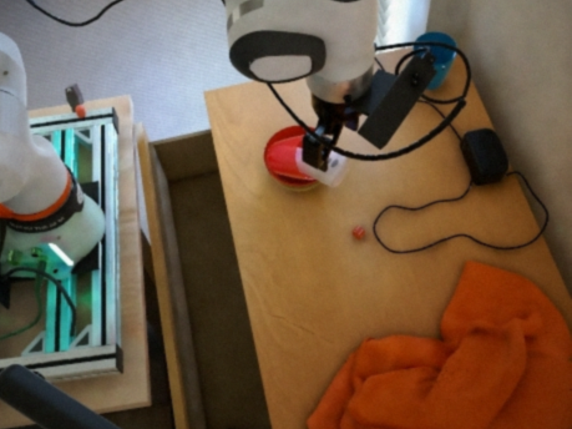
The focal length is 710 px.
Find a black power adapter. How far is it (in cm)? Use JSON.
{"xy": [481, 149], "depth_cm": 118.3}
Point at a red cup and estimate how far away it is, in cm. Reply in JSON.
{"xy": [288, 166], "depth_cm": 115.2}
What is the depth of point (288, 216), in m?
1.198
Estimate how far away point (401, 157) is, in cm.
123.3
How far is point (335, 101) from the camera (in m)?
0.905
